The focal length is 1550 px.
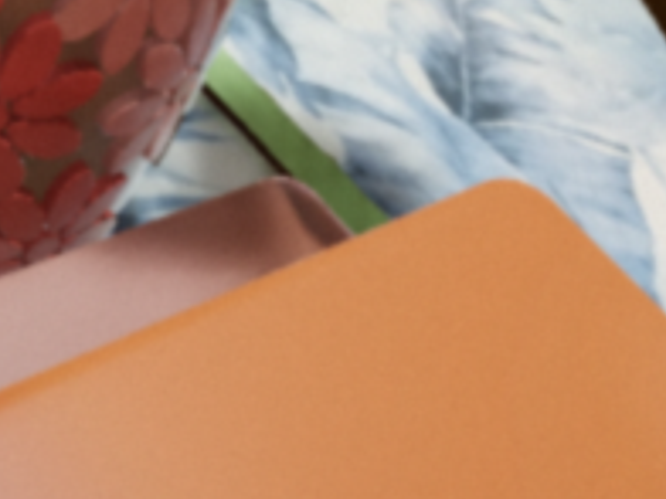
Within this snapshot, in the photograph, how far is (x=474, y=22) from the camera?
681mm

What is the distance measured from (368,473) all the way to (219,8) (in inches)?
7.01

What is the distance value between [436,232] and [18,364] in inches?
3.46

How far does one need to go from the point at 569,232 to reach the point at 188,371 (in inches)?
4.25

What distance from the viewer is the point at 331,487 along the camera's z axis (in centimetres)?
25.3

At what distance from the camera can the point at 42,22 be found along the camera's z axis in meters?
0.353

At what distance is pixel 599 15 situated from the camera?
73.5 centimetres

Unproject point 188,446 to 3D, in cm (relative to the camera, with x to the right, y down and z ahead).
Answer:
(-2.3, 3.1, 24.5)

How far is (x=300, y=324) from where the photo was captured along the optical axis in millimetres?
275

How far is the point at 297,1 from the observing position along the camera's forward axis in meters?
0.630

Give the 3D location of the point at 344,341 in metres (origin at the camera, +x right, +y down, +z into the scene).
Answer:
(0.002, 0.016, 0.277)

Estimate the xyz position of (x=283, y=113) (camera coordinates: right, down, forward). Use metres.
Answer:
(-0.018, -0.050, 0.566)

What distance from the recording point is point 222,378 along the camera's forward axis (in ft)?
0.846

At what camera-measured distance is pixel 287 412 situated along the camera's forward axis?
0.851 ft

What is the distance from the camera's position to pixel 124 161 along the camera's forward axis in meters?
0.408
